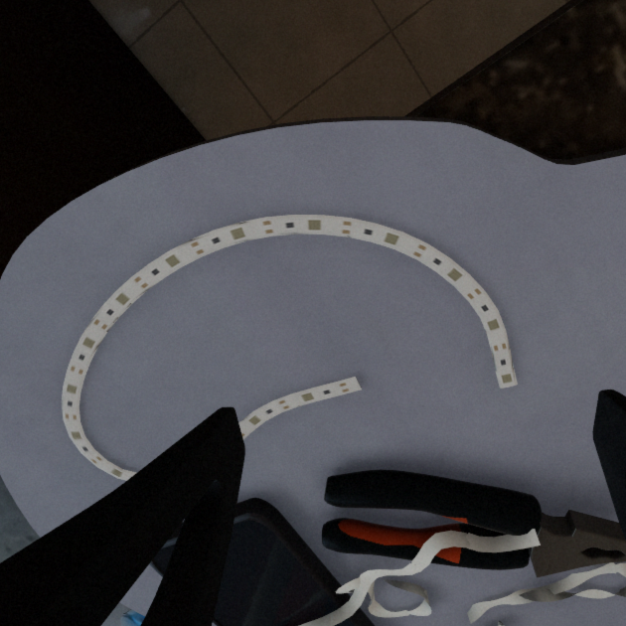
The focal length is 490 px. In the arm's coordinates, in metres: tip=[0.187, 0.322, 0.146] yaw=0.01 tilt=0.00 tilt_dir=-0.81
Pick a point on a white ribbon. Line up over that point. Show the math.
White ribbon: at (333, 618)
Spot straight below the gripper: (403, 249)
Error right in the picture ≈ -0.050 m
Error up in the picture ≈ -0.214 m
Picture right, in the arm's axes = (cos(yaw), sin(yaw)) = (cos(0.01), sin(0.01)) = (1.000, 0.010)
Picture up, in the arm's axes = (-sin(yaw), cos(yaw)) = (-0.010, 1.000)
Move = error right × picture right + error up × picture up = -0.050 × (1.000, 0.010) + (-0.214) × (-0.010, 1.000) = (-0.048, -0.214) m
Goal = tip + move = (0.187, 0.322) + (-0.048, -0.214) = (0.139, 0.108) m
Length of the move = √((-0.048)² + (-0.214)²) = 0.219 m
Lined up before the move (within 0.02 m)? 0.219 ≥ 0.02, so no
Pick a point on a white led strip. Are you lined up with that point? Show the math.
White led strip: at (246, 233)
Spot straight below the gripper: (403, 249)
Error right in the picture ≈ -0.058 m
Error up in the picture ≈ 0.011 m
Picture right, in the arm's axes = (cos(yaw), sin(yaw)) = (cos(0.01), sin(0.01)) = (1.000, 0.010)
Picture up, in the arm's axes = (-sin(yaw), cos(yaw)) = (-0.010, 1.000)
Move = error right × picture right + error up × picture up = -0.058 × (1.000, 0.010) + 0.011 × (-0.010, 1.000) = (-0.058, 0.010) m
Goal = tip + move = (0.187, 0.322) + (-0.058, 0.010) = (0.129, 0.332) m
Length of the move = √((-0.058)² + 0.010²) = 0.059 m
Lined up (within 0.02 m)? 0.059 ≥ 0.02, so no
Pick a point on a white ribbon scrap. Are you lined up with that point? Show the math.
White ribbon scrap: at (546, 592)
Spot straight below the gripper: (403, 249)
Error right in the picture ≈ 0.070 m
Error up in the picture ≈ -0.224 m
Picture right, in the arm's axes = (cos(yaw), sin(yaw)) = (cos(0.01), sin(0.01)) = (1.000, 0.010)
Picture up, in the arm's axes = (-sin(yaw), cos(yaw)) = (-0.010, 1.000)
Move = error right × picture right + error up × picture up = 0.070 × (1.000, 0.010) + (-0.224) × (-0.010, 1.000) = (0.072, -0.223) m
Goal = tip + move = (0.187, 0.322) + (0.072, -0.223) = (0.259, 0.099) m
Length of the move = √(0.072² + (-0.223)²) = 0.234 m
Lined up (within 0.02 m)? 0.234 ≥ 0.02, so no
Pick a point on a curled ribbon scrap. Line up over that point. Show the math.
Curled ribbon scrap: at (373, 605)
Spot straight below the gripper: (403, 249)
Error right in the picture ≈ -0.030 m
Error up in the picture ≈ -0.236 m
Picture right, in the arm's axes = (cos(yaw), sin(yaw)) = (cos(0.01), sin(0.01)) = (1.000, 0.010)
Picture up, in the arm's axes = (-sin(yaw), cos(yaw)) = (-0.010, 1.000)
Move = error right × picture right + error up × picture up = -0.030 × (1.000, 0.010) + (-0.236) × (-0.010, 1.000) = (-0.028, -0.236) m
Goal = tip + move = (0.187, 0.322) + (-0.028, -0.236) = (0.159, 0.086) m
Length of the move = √((-0.028)² + (-0.236)²) = 0.238 m
Lined up before the move (within 0.02 m)? 0.238 ≥ 0.02, so no
